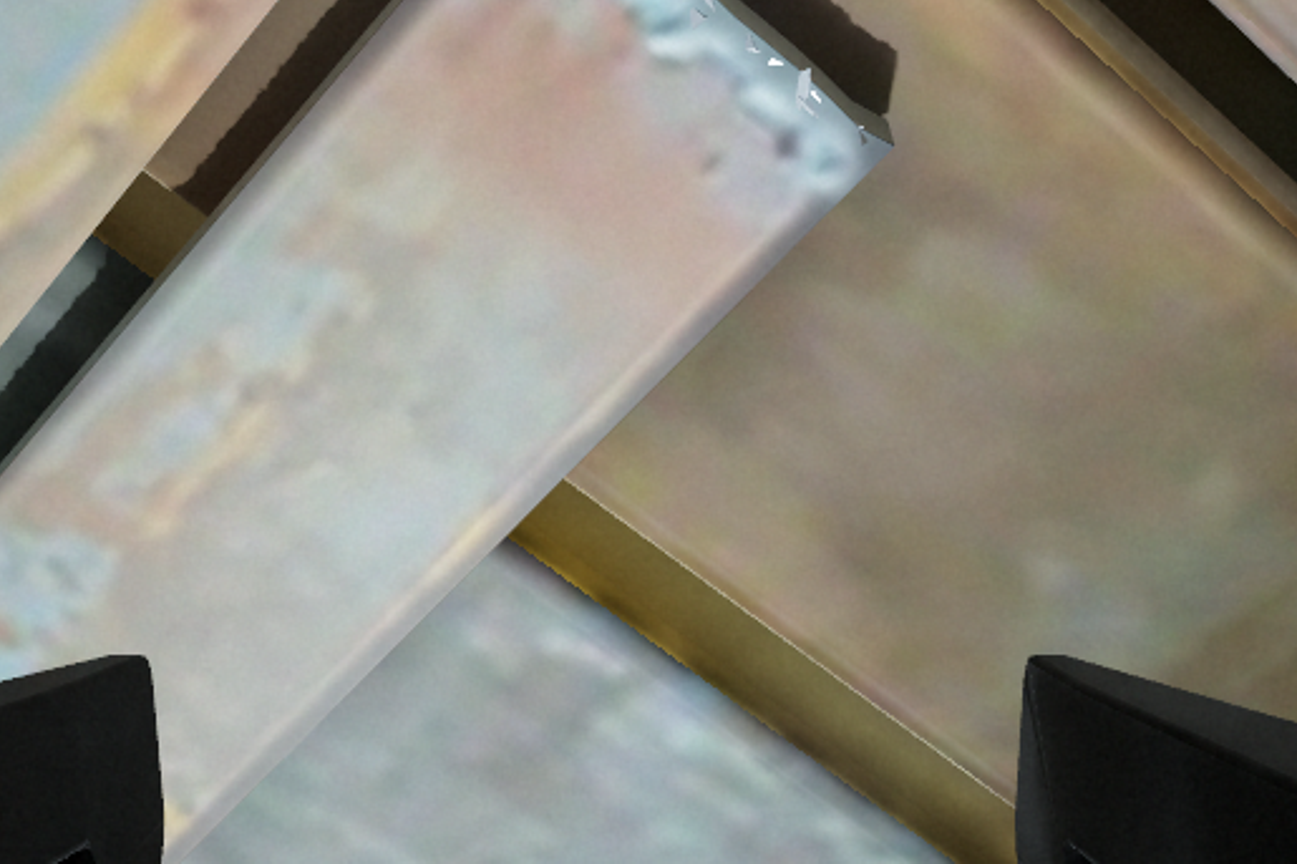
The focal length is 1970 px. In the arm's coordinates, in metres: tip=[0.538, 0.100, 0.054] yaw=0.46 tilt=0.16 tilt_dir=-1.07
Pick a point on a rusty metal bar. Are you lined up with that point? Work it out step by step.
Rusty metal bar: at (605, 170)
Spot straight below the gripper: (608, 313)
Error right in the image: about 0.000 m
Error up in the image: about 0.014 m
Image right, in the arm's axes = (cos(yaw), sin(yaw)) = (cos(0.46), sin(0.46)) = (0.896, 0.444)
Image up, in the arm's axes = (-sin(yaw), cos(yaw)) = (-0.444, 0.896)
Move = error right * image right + error up * image up = 0.000 * (0.896, 0.444) + 0.014 * (-0.444, 0.896) = (-0.006, 0.013) m
New position = tip + move = (0.538, 0.100) + (-0.006, 0.013) = (0.532, 0.113) m
Distance to move = sqrt((-0.006)^2 + 0.013^2) = 0.014 m
Lined up (within 0.02 m)? 0.014 < 0.02, so yes
